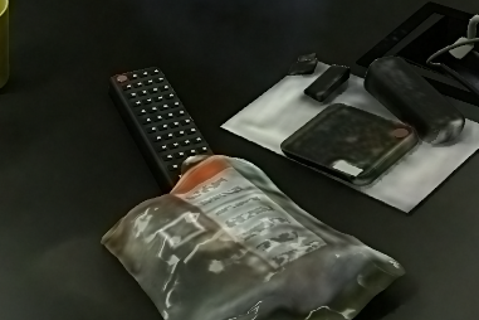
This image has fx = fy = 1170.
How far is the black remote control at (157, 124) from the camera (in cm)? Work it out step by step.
True span ≈ 5.3 cm
Endpoints: (133, 139), (185, 109)
Apparent span = √((185 - 133)² + (139 - 109)²) = 60 px
Depth = focal length · true span / apparent span = 1170 · 5.3 / 60 = 103.3 cm
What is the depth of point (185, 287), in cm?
84.5
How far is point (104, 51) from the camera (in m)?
1.165
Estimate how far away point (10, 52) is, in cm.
118.3
